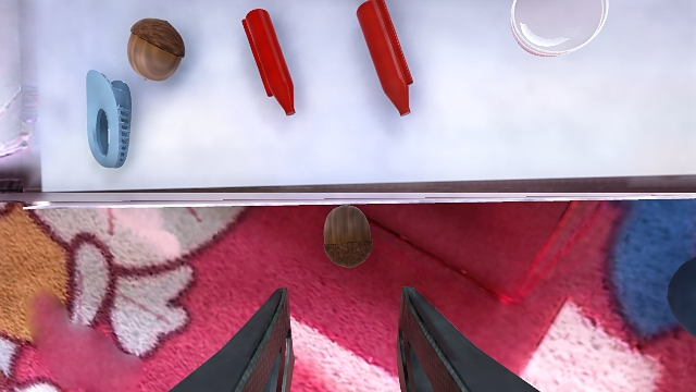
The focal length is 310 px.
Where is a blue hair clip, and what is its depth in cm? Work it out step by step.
Pixel: (102, 124)
Edges: (108, 80), (108, 167)
Size in the image = 167 - 80 = 87 px
Physical size ≈ 3.4 cm
Depth = focal length × physical size / size in the image = 310 × 3.4 / 87 = 12.1 cm
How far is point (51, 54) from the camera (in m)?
0.134
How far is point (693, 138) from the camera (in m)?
0.111
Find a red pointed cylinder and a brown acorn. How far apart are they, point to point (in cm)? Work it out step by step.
Red pointed cylinder: at (257, 29), depth ≈ 11.5 cm
Brown acorn: at (343, 246), depth ≈ 10.7 cm
Difference across the image ≈ 8.5 cm
Depth difference = 11.5 - 10.7 = 0.8 cm
Total distance = √(difference across the image² + depth difference²) = √(8.5² + 0.8²) = 8.5 cm
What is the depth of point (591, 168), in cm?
11.4
